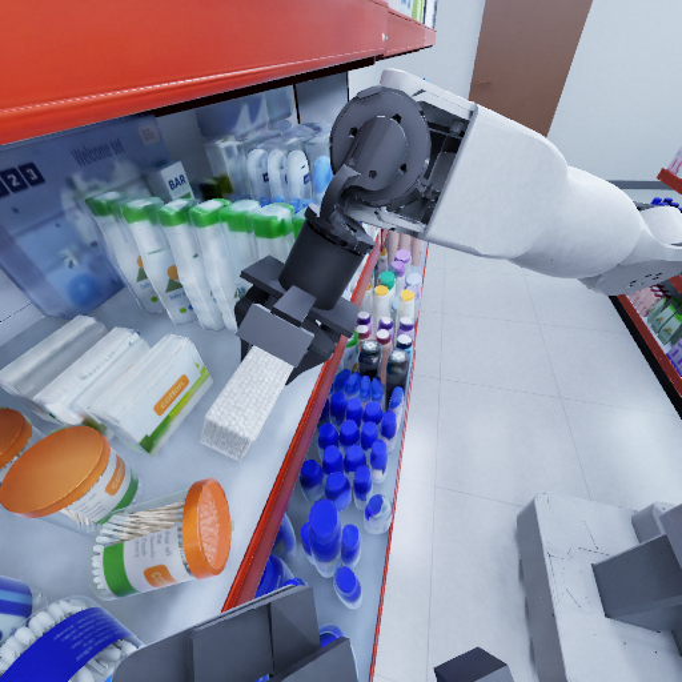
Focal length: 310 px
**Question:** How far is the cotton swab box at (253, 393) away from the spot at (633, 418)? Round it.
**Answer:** 193cm

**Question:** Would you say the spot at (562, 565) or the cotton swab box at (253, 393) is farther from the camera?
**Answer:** The spot at (562, 565)

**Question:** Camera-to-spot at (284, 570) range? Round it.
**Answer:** 42cm

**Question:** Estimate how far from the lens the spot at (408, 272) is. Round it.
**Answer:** 92cm

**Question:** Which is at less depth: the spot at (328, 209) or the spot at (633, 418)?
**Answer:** The spot at (328, 209)

